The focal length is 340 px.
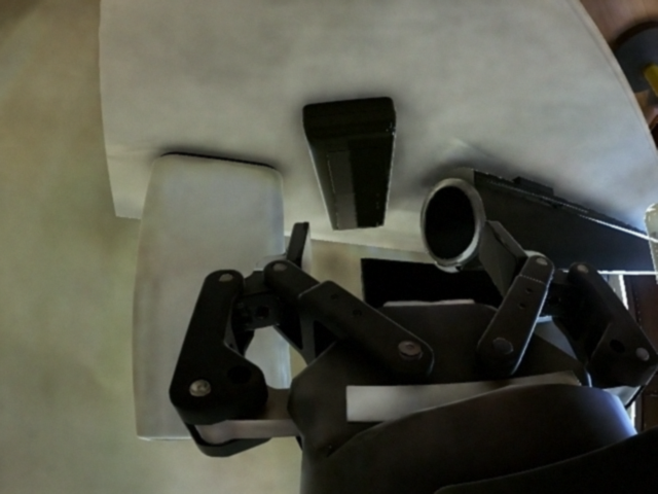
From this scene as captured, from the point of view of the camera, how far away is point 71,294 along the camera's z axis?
284 mm

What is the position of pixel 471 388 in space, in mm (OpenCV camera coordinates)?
(33, 32, 68)

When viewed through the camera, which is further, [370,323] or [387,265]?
[387,265]

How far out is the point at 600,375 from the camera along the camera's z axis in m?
0.072

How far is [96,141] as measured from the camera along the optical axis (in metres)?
0.337

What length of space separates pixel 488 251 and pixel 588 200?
31.1 centimetres

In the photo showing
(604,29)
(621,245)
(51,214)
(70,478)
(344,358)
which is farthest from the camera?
(604,29)

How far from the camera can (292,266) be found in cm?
11.7

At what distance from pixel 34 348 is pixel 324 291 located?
351 millimetres

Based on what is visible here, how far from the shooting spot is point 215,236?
204 mm

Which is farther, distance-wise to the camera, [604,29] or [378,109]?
[604,29]

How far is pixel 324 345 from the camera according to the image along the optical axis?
0.104m

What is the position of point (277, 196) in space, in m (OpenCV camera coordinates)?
(-0.037, -0.036, 0.236)

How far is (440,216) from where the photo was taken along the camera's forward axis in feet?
0.813

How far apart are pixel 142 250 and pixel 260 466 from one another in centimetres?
29.9

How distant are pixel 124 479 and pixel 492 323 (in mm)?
385

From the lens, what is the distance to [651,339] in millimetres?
1109

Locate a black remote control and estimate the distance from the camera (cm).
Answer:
(372,125), 17.6 cm
